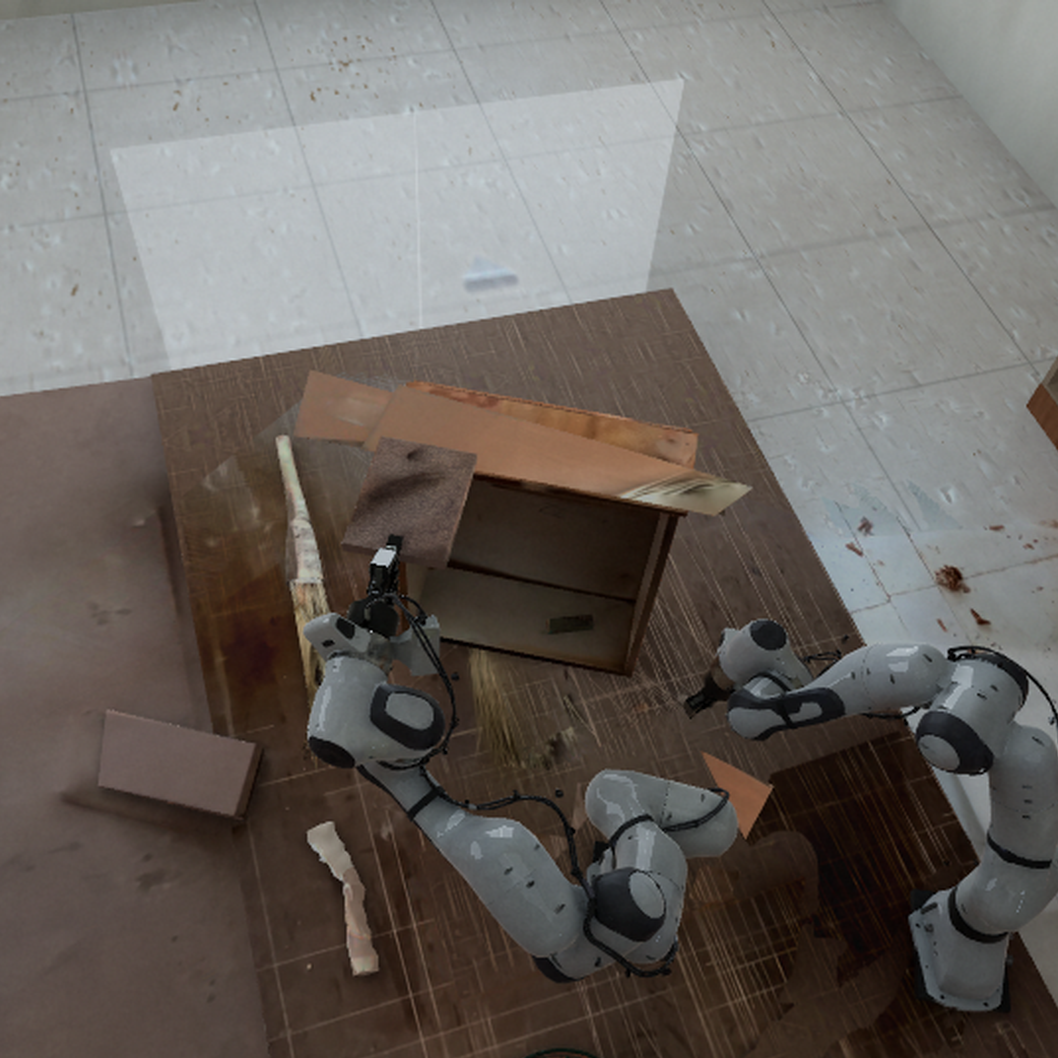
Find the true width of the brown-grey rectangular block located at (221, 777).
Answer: About 0.15 m
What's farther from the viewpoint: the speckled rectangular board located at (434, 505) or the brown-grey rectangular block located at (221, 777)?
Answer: The brown-grey rectangular block
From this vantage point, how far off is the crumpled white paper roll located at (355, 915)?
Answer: About 2.09 m
